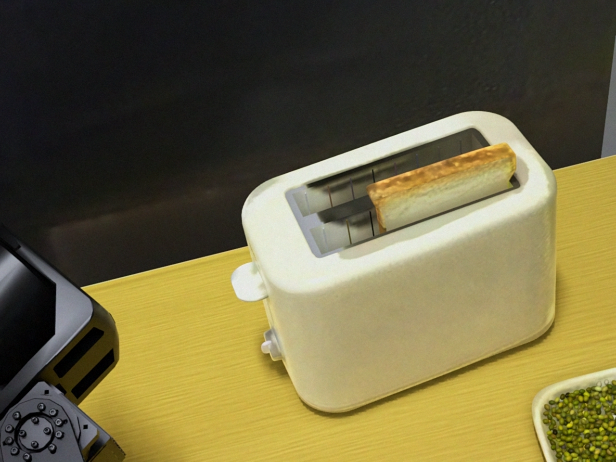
Guess how far the surface at (400, 280) is from the lens.
[1] 102.9 inches
[2] 26.8 inches
[3] 201.7 inches
[4] 52.5 inches
2
Checking: how far is the cream toaster at (403, 333) from my camera right now?
[1] 15.1 inches
[2] 28.4 inches
2
The surface at (498, 197) is less than 60 inches from camera, true?
[1] Yes
[2] No
1
